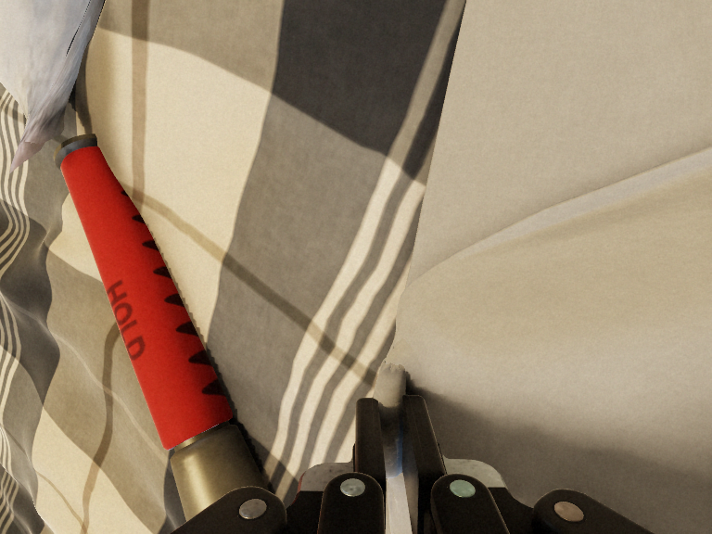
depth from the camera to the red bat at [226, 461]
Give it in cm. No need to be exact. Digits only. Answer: 21
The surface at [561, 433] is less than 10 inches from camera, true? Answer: yes
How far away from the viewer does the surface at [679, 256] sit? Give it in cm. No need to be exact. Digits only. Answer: 9
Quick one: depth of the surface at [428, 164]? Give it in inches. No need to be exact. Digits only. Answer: 6
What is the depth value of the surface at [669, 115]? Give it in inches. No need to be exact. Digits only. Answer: 4
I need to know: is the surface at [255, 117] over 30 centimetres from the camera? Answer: no
